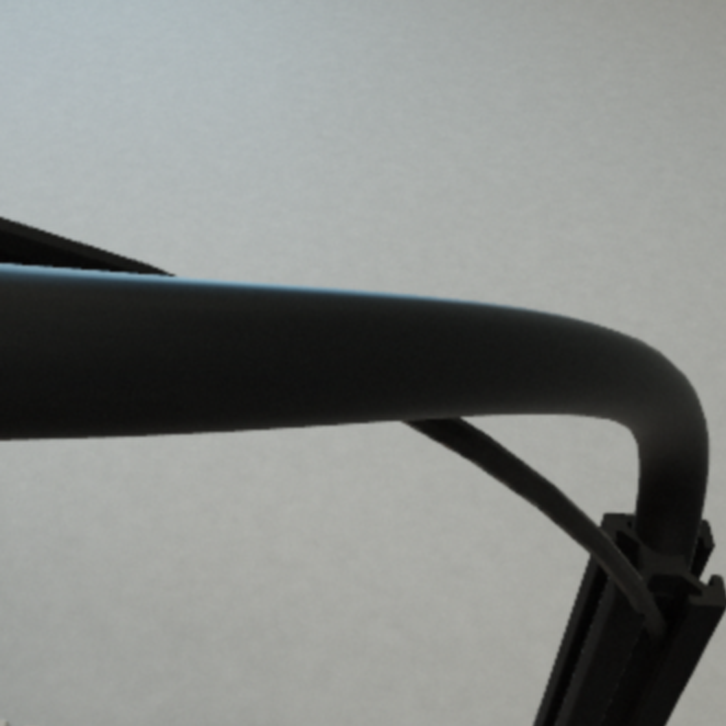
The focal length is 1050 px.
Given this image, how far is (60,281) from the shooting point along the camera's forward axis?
0.223ft

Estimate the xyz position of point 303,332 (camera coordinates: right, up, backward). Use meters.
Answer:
(-0.005, 0.002, -0.081)

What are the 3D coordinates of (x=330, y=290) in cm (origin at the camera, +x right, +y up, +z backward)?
(-0.3, 0.6, -8.9)

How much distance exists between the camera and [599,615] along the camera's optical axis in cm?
21.1

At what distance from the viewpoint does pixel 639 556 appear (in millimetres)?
209

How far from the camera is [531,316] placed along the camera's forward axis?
11.4cm

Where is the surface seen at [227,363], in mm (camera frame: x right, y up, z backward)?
(-10, 0, -75)

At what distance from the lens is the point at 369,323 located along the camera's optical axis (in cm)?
8.7

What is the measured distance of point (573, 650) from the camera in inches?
9.31

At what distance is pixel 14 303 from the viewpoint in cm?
6.4

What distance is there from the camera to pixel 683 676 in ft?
0.712

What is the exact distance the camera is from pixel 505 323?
0.107m

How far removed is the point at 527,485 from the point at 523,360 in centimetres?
4.6
